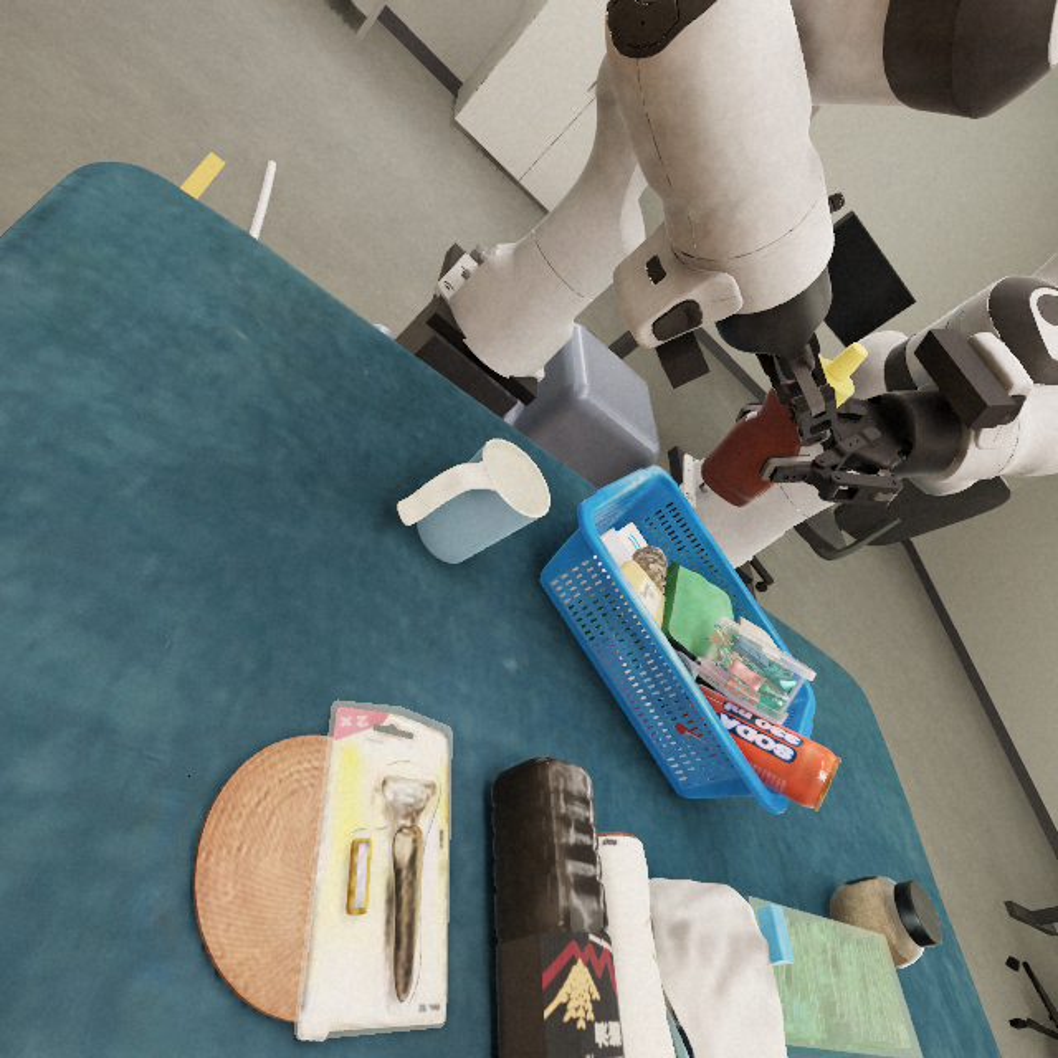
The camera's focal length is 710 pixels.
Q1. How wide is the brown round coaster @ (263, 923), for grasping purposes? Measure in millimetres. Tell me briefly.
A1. Roughly 69 mm.

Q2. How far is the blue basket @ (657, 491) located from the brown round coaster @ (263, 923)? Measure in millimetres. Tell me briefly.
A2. Roughly 637 mm.

